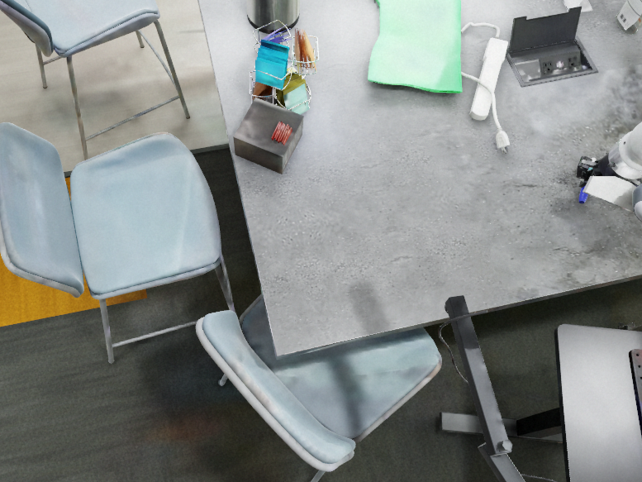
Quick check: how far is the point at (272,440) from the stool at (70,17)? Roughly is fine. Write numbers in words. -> one hundred sixty-eight centimetres
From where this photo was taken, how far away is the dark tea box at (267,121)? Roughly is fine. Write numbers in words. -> one hundred thirty-eight centimetres
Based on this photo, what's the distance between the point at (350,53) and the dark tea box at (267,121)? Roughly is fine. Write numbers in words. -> thirty-seven centimetres
